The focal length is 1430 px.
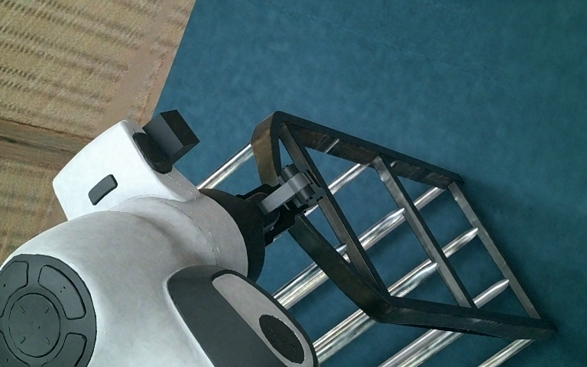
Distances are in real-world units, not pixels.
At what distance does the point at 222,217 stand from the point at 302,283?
0.875 ft

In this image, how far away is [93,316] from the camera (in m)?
0.693

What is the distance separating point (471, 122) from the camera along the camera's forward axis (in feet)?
4.655

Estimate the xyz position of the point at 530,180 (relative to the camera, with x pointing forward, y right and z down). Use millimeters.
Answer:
(1380, 228, -3)

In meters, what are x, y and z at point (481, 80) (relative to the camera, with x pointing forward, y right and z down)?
(1.419, 0.186, -0.102)

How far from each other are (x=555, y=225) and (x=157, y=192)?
0.628 metres

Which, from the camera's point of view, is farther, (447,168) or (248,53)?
(248,53)

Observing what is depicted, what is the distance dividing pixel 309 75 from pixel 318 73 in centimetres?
1.1

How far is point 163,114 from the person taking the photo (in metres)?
0.864

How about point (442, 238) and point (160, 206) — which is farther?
point (442, 238)

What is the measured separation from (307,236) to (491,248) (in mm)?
384

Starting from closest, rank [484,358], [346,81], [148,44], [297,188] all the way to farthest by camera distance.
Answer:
[297,188] → [484,358] → [346,81] → [148,44]

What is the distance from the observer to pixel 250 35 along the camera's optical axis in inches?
61.54

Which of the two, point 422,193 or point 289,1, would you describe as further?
point 289,1

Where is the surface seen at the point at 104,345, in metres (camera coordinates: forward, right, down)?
(0.695, -0.092, 0.079)

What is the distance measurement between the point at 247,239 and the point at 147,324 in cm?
17.1

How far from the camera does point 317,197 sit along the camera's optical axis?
3.120 ft

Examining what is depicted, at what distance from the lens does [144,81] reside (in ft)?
7.442

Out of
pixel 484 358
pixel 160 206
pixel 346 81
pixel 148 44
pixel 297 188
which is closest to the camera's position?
pixel 160 206

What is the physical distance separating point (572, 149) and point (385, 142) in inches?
7.82

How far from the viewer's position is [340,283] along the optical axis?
103.9cm

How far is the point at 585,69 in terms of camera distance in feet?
4.482

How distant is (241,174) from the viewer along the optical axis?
5.076 ft
